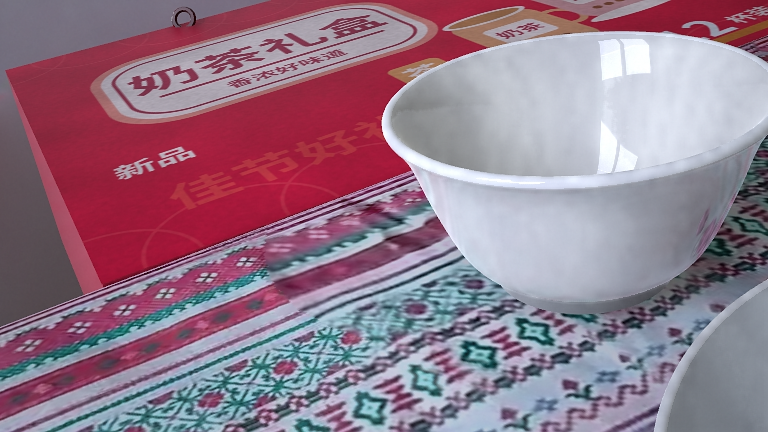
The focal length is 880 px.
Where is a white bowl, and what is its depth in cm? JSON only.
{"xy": [584, 148], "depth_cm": 29.6}
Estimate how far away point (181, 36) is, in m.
0.592
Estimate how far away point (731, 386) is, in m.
0.181
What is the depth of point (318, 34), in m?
0.559
